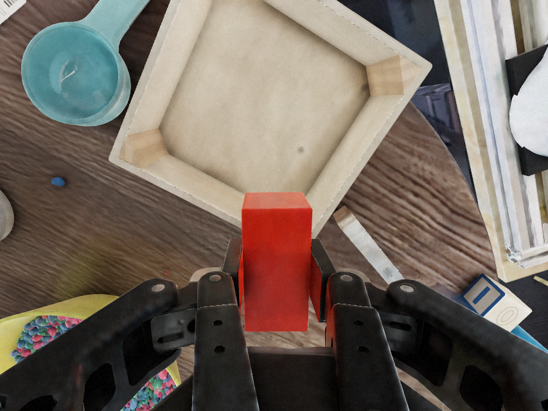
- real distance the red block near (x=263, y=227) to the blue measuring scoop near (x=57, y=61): 0.192 m
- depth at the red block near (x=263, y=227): 0.124 m
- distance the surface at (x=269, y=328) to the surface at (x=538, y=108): 0.465 m
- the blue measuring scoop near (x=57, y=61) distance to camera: 0.196 m
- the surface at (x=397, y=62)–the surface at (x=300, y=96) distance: 0.069 m
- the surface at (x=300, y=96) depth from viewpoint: 0.214 m
